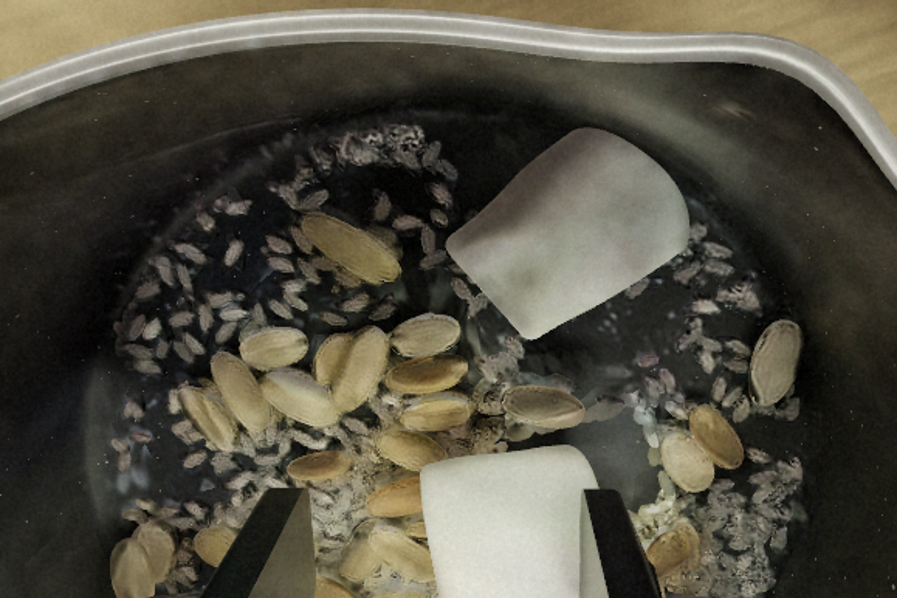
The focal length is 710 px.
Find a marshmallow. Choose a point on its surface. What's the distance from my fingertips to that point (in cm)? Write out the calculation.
Where the fingertips would meet: pixel (446, 529), depth ≈ 12.8 cm
Marshmallow: pixel (479, 507), depth ≈ 12.6 cm
Forward = object depth - fingertip depth = 12.6 - 12.8 = -0.2 cm
Right of the fingertips ≈ 0.6 cm
Down from the fingertips ≈ -0.4 cm
Distance = √(forward² + right² + down²) = √((-0.2)² + 0.6² + (-0.4)²) = 0.7 cm
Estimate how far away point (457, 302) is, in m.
0.139
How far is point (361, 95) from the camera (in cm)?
11.6
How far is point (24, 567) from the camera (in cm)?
13.2
